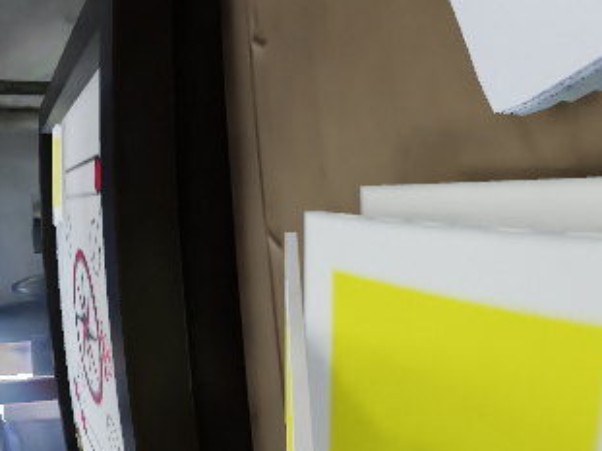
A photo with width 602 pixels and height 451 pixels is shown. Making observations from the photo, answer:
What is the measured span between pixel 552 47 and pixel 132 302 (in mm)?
205

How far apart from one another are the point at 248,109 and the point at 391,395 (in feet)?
0.59

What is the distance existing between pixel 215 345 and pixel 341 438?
0.476 ft

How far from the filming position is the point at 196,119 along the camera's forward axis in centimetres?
27.0

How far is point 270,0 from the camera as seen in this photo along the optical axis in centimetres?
23.8

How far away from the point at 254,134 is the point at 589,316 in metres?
0.20

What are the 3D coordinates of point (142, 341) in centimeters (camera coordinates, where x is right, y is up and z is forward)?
(-7.3, -5.5, 24.2)

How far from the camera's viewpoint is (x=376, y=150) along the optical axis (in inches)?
7.14

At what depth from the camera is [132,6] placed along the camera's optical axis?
0.778 feet

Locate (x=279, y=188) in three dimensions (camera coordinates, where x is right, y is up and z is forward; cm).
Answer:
(-0.9, 1.6, 23.9)

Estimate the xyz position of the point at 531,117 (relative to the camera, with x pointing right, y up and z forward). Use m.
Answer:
(0.059, 0.026, 0.128)

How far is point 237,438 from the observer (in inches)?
10.77

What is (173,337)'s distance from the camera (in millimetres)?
250

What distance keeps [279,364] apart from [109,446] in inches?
10.23

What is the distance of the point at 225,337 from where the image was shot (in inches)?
10.76

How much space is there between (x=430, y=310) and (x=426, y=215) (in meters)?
0.02

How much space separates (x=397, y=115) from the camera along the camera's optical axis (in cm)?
17.1

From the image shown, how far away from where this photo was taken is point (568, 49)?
92 millimetres
